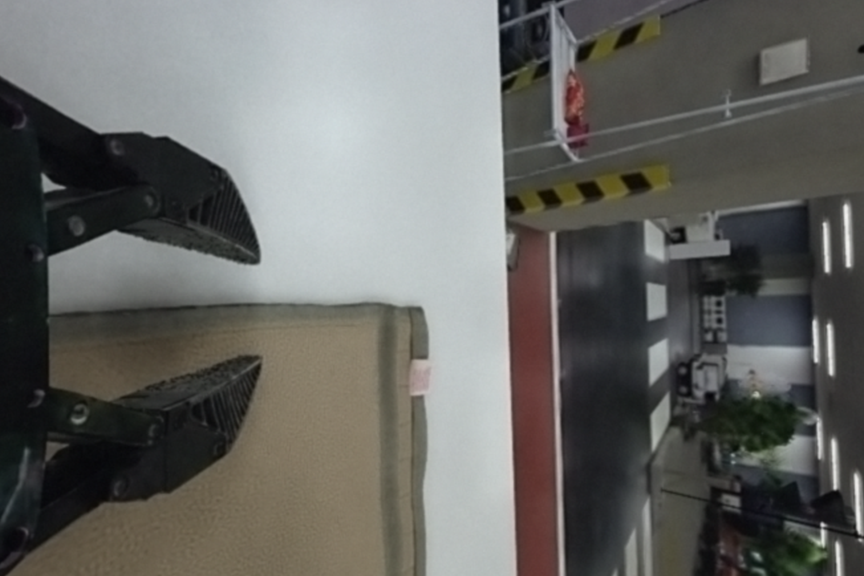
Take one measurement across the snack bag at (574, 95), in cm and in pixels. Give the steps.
Actual size ≈ 19.8 cm
Edges: (573, 124), (576, 75)
Size in pixels = √((576 - 573)² + (124 - 75)²) = 49 px
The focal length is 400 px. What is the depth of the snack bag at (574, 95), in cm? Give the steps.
Distance = focal length · actual size / size in pixels = 400 · 19.8 / 49 = 161.6 cm
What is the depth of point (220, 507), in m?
0.198
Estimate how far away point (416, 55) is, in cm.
34.6
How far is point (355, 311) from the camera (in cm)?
27.4
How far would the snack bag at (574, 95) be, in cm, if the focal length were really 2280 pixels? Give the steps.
Distance = focal length · actual size / size in pixels = 2280 · 19.8 / 49 = 921.3 cm
